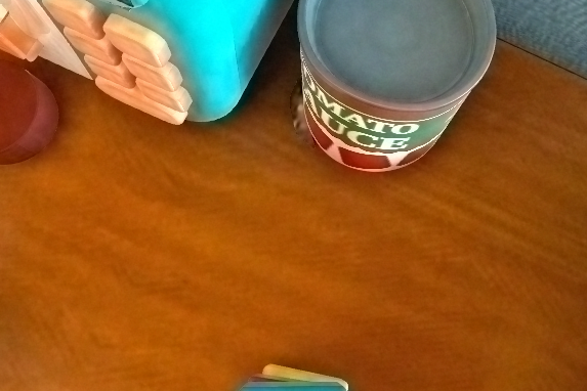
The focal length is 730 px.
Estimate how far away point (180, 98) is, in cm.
25.7
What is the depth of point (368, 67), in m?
0.254
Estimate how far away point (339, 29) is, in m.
0.257
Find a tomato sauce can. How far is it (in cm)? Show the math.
Position in the image: (406, 26)
Edge pixels: (300, 44), (491, 60)
Apparent span = sqrt((491 - 300)^2 + (60 - 44)^2) = 192 px
True span ≈ 6.5 cm
Depth = focal length * true span / apparent span = 730 * 6.5 / 192 = 24.7 cm
